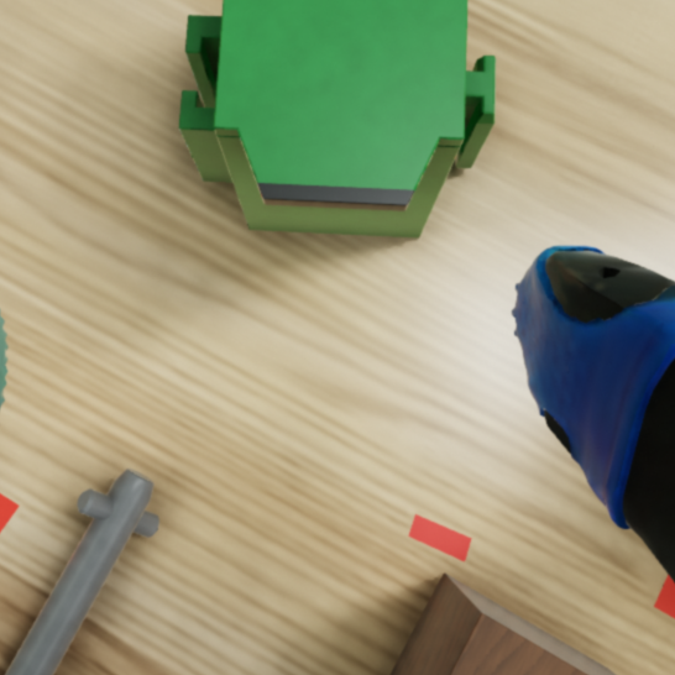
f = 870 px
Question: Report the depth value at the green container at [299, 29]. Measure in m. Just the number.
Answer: 0.159

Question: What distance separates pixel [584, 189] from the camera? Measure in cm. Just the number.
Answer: 23.6

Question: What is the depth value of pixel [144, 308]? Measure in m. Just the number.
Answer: 0.230

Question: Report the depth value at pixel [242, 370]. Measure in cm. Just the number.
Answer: 22.9

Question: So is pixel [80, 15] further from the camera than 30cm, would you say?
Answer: no

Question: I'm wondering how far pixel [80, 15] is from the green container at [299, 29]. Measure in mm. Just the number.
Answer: 110

